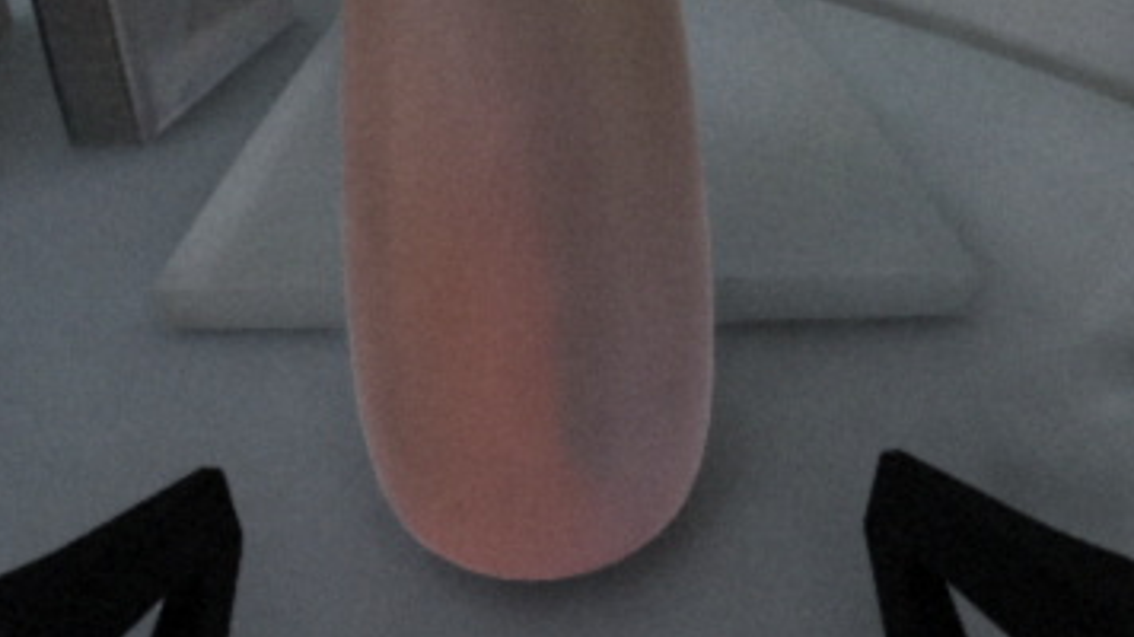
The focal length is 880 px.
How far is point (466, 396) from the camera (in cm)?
12.6
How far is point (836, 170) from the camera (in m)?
0.25
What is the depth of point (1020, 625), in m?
0.07
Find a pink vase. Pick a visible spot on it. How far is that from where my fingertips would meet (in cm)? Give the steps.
Where the fingertips would meet: at (552, 502), depth ≈ 11.5 cm
Pink vase: at (527, 173), depth ≈ 10.9 cm
Forward = object depth − fingertip depth = 10.9 − 11.5 = -0.6 cm
Right of the fingertips ≈ -0.3 cm
Down from the fingertips ≈ -4.3 cm
Total distance = √(forward² + right² + down²) = √((-0.6)² + (-0.3)² + (-4.3)²) = 4.4 cm
